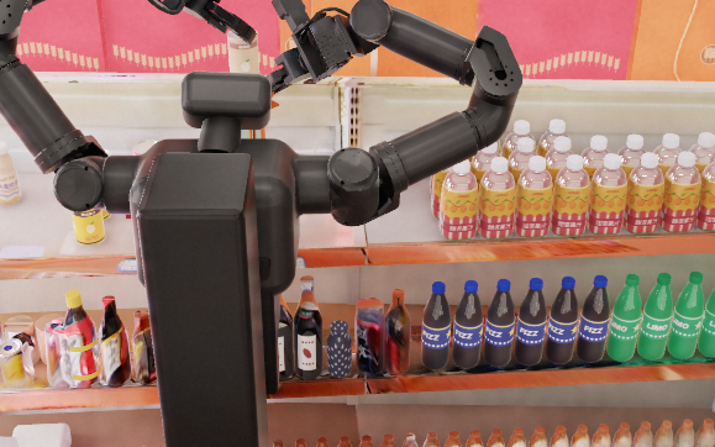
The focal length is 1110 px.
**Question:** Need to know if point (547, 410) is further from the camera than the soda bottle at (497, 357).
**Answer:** Yep

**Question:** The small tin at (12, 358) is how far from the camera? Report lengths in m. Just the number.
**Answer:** 2.40

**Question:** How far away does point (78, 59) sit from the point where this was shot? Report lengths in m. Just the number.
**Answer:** 2.47

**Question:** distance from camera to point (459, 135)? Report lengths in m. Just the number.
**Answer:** 1.87

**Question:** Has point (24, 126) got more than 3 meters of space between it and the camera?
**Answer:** Nope

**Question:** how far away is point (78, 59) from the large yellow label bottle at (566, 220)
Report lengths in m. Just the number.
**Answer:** 1.12

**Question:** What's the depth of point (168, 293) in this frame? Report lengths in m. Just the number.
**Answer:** 1.59

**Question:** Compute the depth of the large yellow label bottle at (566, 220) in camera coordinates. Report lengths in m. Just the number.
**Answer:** 2.30

